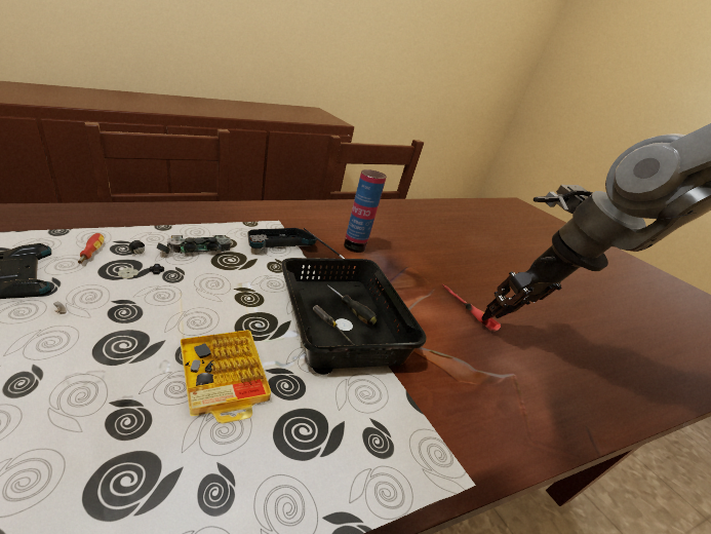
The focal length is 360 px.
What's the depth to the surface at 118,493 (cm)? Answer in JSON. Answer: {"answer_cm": 31.0}
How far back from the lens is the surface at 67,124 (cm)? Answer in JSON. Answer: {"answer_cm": 124.8}
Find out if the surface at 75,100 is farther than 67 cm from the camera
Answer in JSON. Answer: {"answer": true}
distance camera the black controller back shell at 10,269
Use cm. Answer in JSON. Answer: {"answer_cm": 51.5}
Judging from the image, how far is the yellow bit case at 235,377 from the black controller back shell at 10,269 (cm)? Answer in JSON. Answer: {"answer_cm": 43.8}
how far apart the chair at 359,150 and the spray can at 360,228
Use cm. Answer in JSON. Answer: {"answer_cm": 63.2}
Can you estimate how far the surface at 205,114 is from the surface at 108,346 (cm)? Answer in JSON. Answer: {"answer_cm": 136.7}
